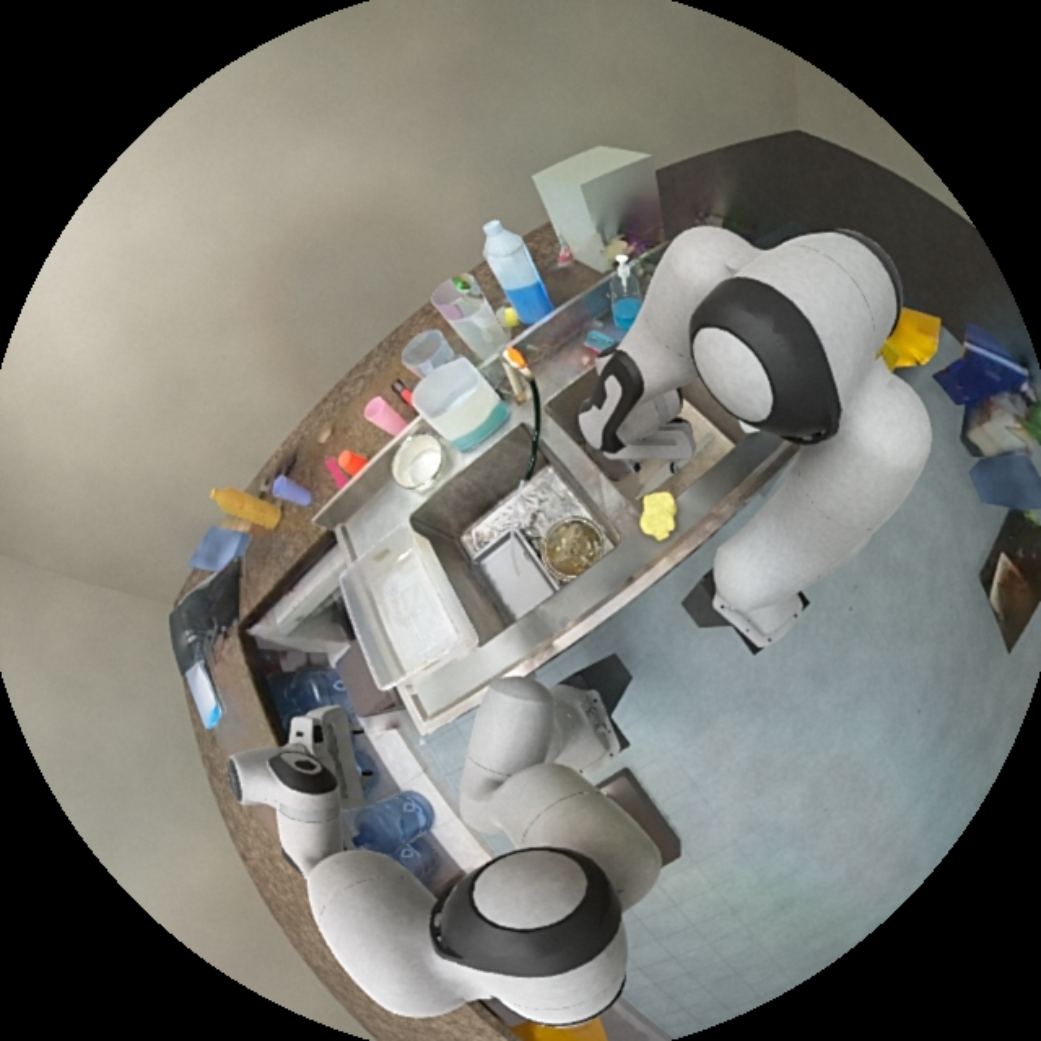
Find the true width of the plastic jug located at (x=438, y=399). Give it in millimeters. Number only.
179
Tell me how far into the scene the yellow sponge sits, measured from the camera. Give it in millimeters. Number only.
786
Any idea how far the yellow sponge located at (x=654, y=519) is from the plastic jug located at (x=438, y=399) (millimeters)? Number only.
662
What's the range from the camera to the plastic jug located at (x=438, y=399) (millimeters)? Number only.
998
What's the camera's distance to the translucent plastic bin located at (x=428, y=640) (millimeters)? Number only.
938
